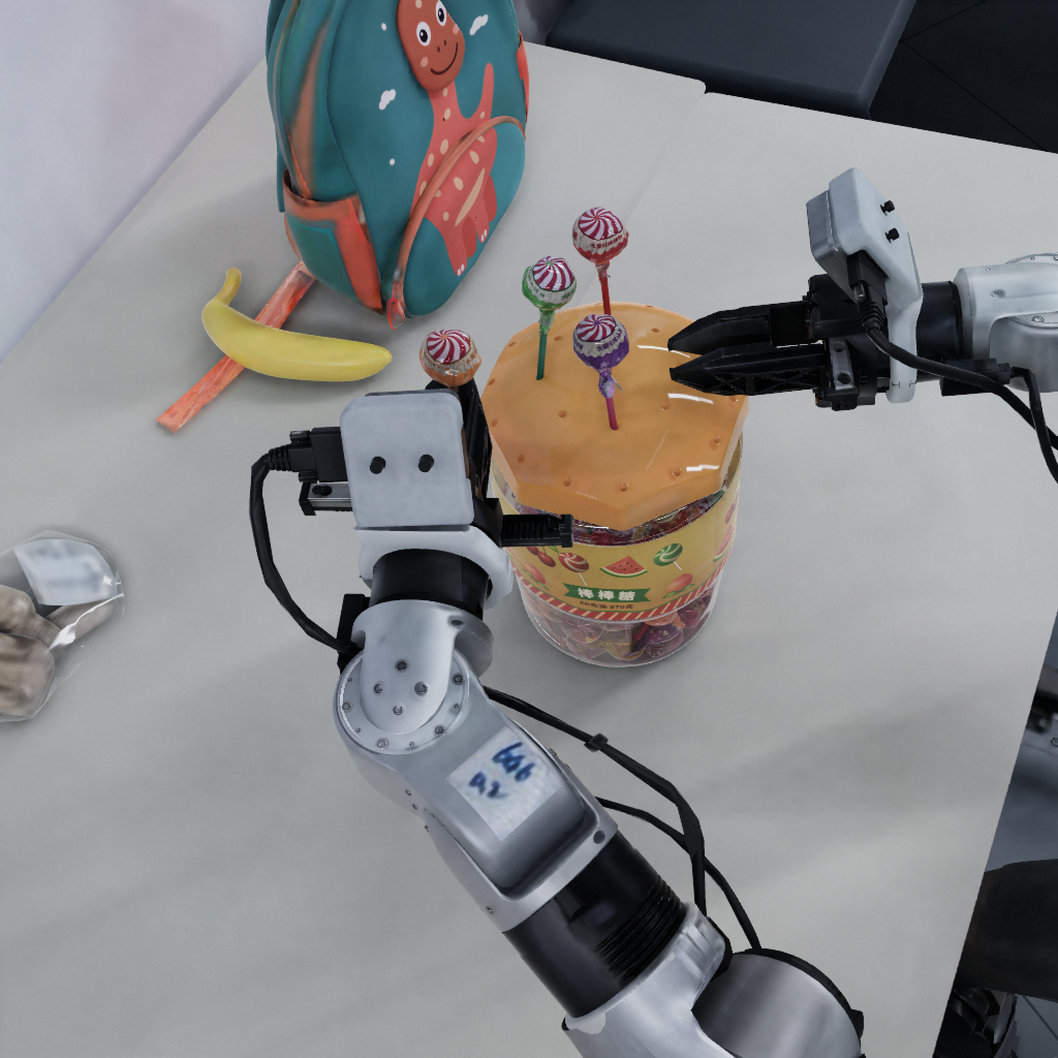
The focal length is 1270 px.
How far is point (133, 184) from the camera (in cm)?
112.7
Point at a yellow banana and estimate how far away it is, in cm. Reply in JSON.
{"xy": [265, 350], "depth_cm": 97.2}
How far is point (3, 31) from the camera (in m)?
0.938
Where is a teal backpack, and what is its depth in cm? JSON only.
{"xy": [375, 105], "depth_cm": 88.7}
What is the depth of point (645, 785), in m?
0.790
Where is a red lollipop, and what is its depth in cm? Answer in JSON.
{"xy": [602, 239], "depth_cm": 64.4}
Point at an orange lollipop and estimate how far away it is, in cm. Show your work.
Location: (458, 359)
Opposite edges: (422, 340), (475, 371)
Apparent size = √((475 − 422)² + (371 − 340)²) = 61 px
Actual size ≈ 2.8 cm
Distance from the camera = focal length × actual size ÷ apparent size = 1270 × 2.8 ÷ 61 = 58.3 cm
